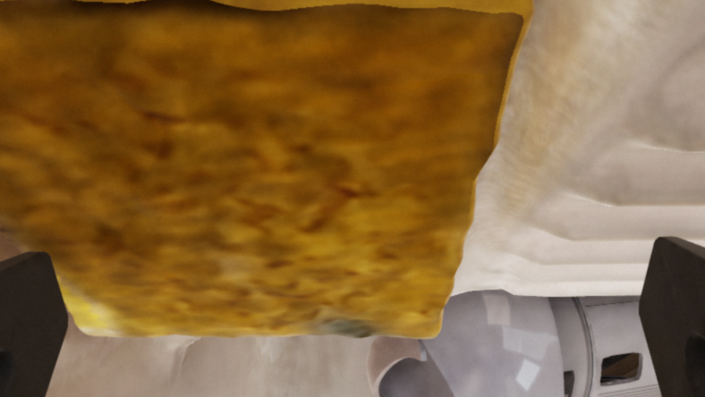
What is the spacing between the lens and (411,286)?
0.416 feet

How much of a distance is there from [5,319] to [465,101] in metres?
0.065

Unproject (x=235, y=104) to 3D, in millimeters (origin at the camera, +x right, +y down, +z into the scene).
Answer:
(-14, -11, 79)

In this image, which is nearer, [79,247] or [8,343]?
[8,343]

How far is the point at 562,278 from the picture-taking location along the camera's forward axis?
164mm

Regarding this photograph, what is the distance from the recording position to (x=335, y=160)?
89mm

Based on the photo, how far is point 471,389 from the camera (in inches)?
8.75

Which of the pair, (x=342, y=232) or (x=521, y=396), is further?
(x=521, y=396)

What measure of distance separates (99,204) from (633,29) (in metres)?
0.076

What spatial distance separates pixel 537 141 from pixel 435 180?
0.019 m

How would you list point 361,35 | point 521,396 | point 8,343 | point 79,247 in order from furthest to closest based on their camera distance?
point 521,396 > point 79,247 > point 8,343 > point 361,35

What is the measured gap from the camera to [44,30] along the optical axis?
69 millimetres

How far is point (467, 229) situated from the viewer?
106 mm

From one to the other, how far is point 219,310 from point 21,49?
74 mm

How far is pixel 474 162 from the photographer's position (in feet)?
0.293

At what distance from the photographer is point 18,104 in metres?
0.079

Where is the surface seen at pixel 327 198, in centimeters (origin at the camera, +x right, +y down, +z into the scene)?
(-0.4, 0.0, 9.8)

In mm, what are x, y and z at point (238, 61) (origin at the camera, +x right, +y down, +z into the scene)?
(-13, -15, 72)

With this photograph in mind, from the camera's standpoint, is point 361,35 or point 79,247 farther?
point 79,247

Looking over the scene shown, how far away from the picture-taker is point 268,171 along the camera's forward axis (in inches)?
3.59

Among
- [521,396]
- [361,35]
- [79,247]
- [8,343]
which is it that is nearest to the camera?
[361,35]

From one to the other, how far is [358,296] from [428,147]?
0.053 meters

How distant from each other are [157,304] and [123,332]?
0.72 inches
